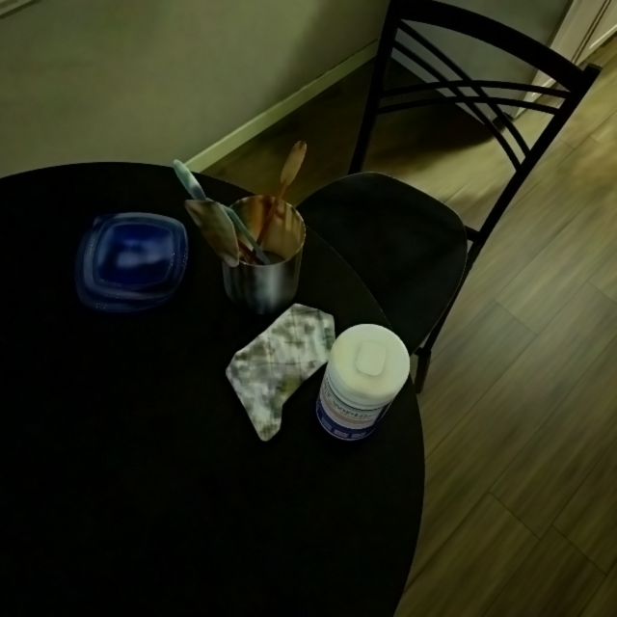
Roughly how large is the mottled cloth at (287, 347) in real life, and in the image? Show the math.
True size ≈ 20.6 cm
Opposite edges: (245, 408), (315, 308)
Size in pixels = √((315 - 245)² + (408 - 308)²) = 122 px
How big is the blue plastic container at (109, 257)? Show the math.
True size ≈ 17.7 cm
Opposite edges: (82, 255), (187, 255)
Size in pixels = 187 - 82 = 105 px
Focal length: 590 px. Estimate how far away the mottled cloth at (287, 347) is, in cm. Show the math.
Distance = focal length · true size / size in pixels = 590 · 20.6 / 122 = 99.6 cm
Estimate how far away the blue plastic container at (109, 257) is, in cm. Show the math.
Distance = focal length · true size / size in pixels = 590 · 17.7 / 105 = 99.5 cm
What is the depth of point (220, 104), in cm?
194.6
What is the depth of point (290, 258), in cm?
89.7
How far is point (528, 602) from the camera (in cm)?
155.6
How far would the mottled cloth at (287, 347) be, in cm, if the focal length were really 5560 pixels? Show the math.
Distance = focal length · true size / size in pixels = 5560 · 20.6 / 122 = 938.8 cm
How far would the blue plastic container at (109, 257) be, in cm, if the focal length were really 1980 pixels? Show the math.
Distance = focal length · true size / size in pixels = 1980 · 17.7 / 105 = 333.8 cm
